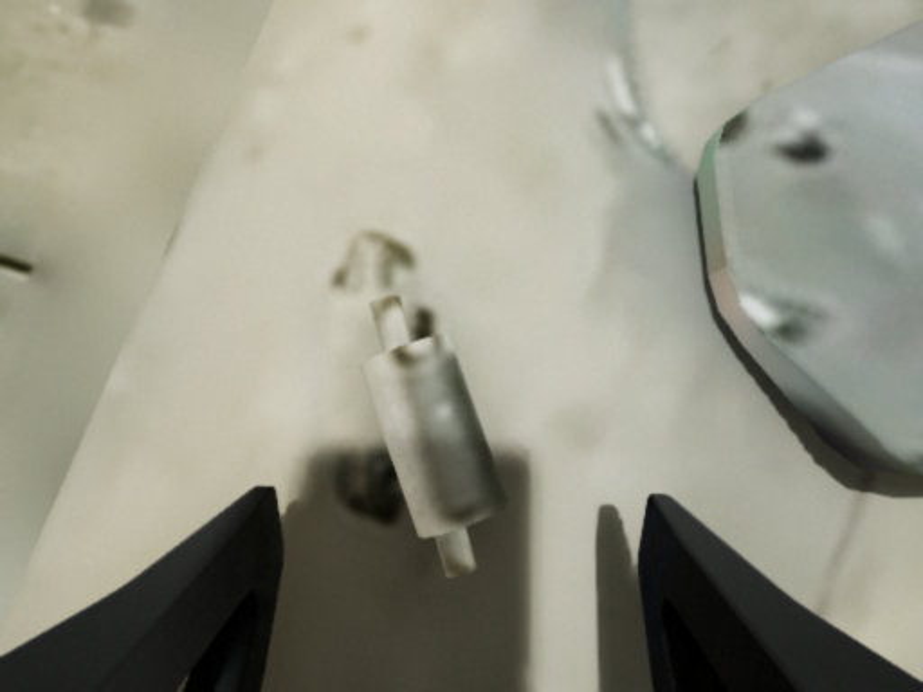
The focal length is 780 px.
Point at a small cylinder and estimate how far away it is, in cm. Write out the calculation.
Pixel: (431, 411)
Edge pixels: (385, 296), (466, 526)
Span in pixels = √((466 - 385)² + (526 - 296)²) = 244 px
True span ≈ 4.3 cm
Distance from the camera = focal length · true span / span in pixels = 780 · 4.3 / 244 = 13.7 cm
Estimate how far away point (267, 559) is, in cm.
11.0
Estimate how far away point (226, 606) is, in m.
0.092
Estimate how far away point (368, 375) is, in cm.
13.5
